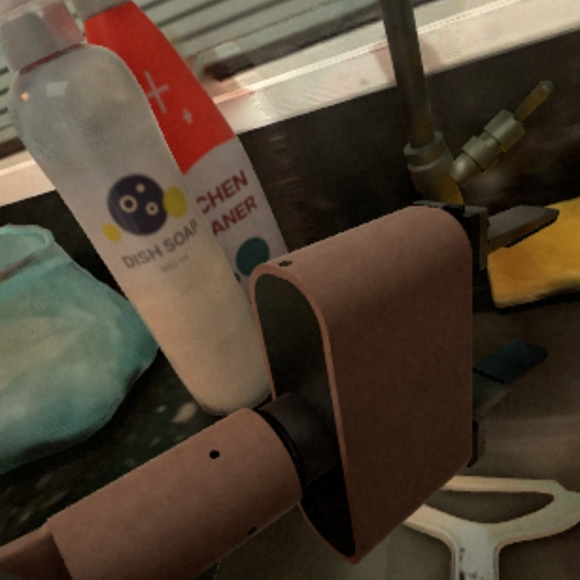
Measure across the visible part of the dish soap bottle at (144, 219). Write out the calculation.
True size ~ 21.0 cm
Endpoints: (47, 57), (256, 406)
Apparent size = sqrt((256 - 47)**2 + (406 - 57)**2) = 407 px
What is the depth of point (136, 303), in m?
0.28
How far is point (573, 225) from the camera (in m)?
0.34
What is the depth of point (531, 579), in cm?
33.8
